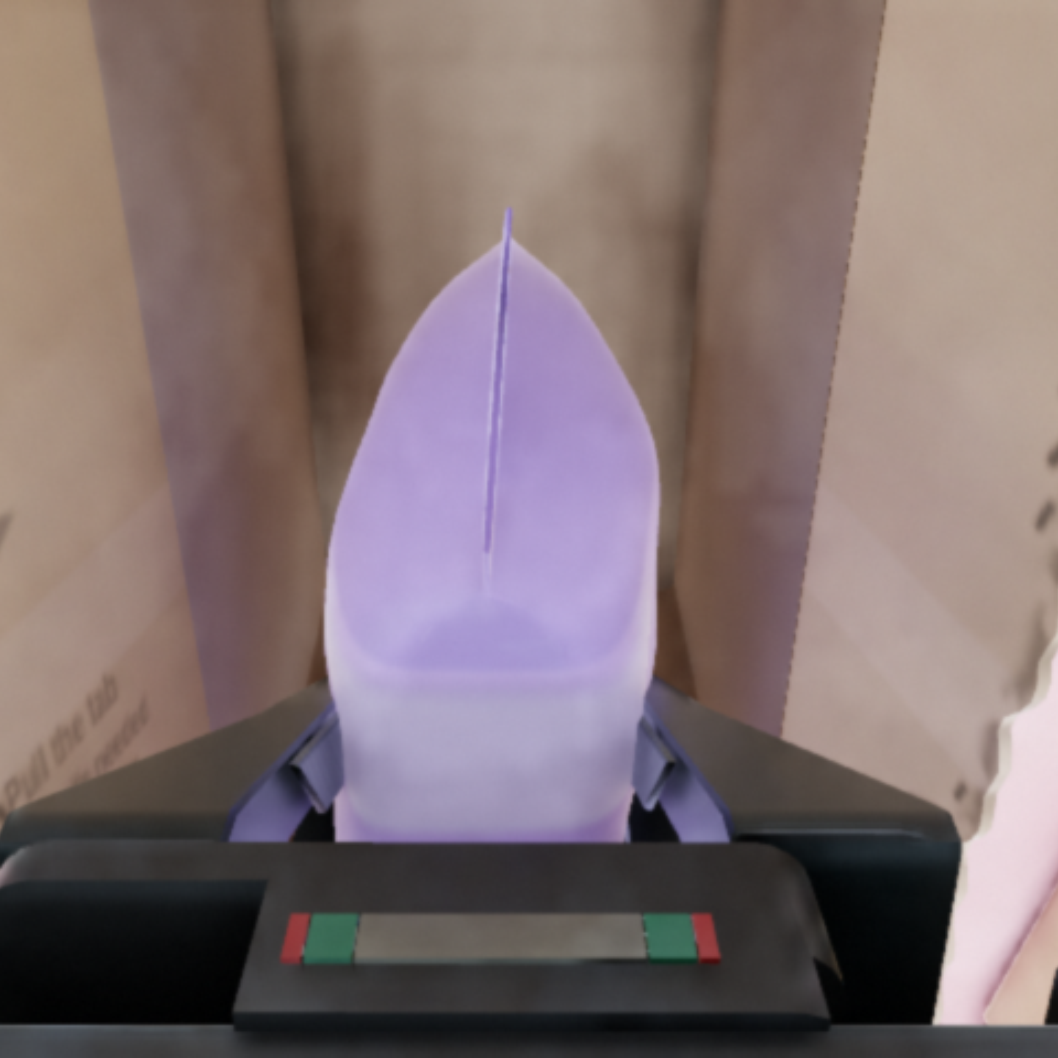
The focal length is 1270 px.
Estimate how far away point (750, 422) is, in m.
0.258
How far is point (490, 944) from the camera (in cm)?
9.6
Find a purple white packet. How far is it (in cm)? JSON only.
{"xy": [521, 735], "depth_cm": 13.9}
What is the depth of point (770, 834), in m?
0.110
